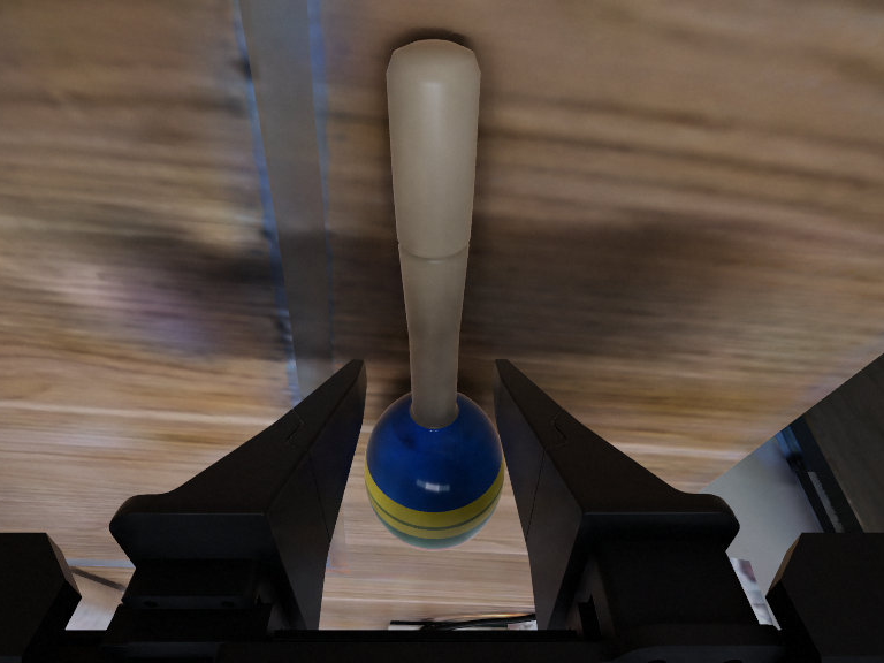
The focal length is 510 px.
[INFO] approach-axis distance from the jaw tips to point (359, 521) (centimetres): 6.7
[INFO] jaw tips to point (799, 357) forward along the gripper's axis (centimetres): 2.8
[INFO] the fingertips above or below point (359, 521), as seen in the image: above
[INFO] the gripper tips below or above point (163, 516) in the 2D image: above
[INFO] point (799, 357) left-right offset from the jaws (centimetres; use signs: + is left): -14.1
